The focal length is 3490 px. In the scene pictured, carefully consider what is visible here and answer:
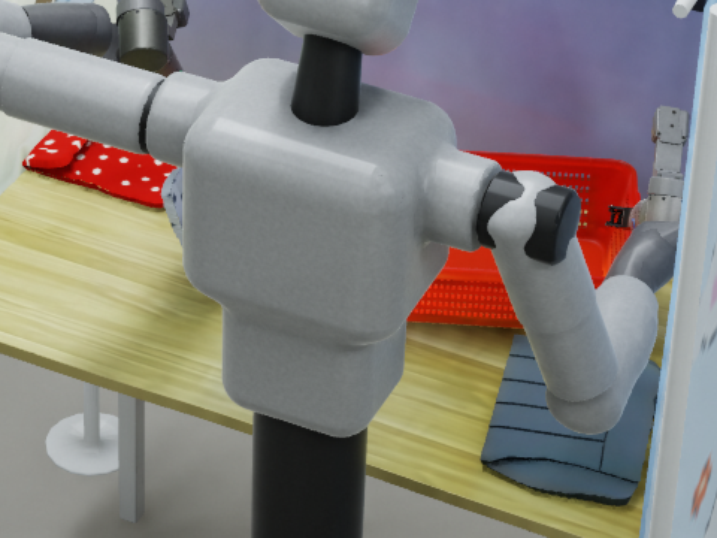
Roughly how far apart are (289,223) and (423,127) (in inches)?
6.87

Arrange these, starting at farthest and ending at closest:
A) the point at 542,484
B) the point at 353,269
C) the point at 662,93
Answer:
1. the point at 662,93
2. the point at 542,484
3. the point at 353,269

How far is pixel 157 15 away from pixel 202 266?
0.451m

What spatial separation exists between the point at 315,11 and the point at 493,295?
31.53 inches

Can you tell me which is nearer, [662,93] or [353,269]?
[353,269]

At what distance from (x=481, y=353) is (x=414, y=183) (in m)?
0.713

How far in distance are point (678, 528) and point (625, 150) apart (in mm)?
634

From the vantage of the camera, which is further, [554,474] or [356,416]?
[554,474]

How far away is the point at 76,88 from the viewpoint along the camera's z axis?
3.771m

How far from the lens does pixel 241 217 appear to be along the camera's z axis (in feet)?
12.044

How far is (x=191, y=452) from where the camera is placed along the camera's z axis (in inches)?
207.71

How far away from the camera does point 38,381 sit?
5.395 meters

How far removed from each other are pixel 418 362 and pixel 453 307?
3.38 inches

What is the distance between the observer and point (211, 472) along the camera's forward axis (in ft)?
17.188

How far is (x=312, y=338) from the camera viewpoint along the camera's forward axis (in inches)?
147.74

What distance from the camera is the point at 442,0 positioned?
447.7 cm

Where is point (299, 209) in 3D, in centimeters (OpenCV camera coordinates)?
(-6.1, -6.1, 363.2)

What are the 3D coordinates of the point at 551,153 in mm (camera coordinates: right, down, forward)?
(251, -150, 4535)

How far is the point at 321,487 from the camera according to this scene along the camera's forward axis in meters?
3.910

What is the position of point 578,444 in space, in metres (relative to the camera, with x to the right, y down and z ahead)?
(0.262, 0.208, 4.141)

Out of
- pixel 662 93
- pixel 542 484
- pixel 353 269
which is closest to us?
pixel 353 269

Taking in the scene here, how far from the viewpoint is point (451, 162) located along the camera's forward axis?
3.648 meters

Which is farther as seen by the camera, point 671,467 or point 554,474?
point 554,474
